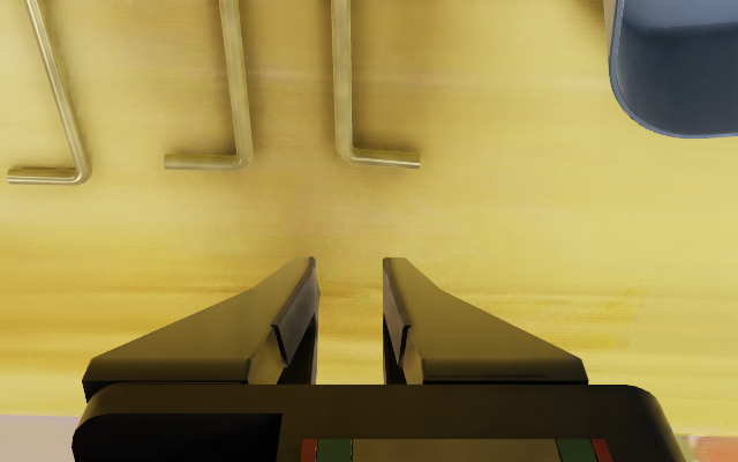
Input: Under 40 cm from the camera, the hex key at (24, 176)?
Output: Yes.
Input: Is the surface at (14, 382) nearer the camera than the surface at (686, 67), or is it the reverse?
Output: The surface at (686, 67).
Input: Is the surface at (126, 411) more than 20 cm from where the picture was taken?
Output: No.
